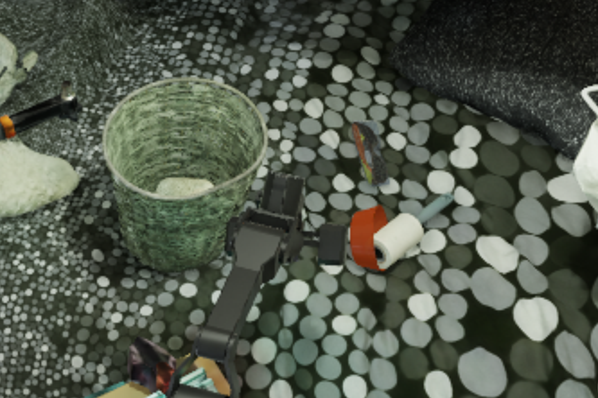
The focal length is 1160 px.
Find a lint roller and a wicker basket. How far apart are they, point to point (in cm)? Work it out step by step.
Lint roller: pixel (412, 232), depth ≈ 211.3 cm
Wicker basket: pixel (171, 246), depth ≈ 200.5 cm
Offset across the image ≈ 41.9 cm
Depth offset = 211.3 - 200.5 = 10.8 cm
Straight-line distance = √(offset across the image² + depth offset²) = √(41.9² + 10.8²) = 43.3 cm
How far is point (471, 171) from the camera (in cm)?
227.7
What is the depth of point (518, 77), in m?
2.33
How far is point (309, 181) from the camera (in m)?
2.24
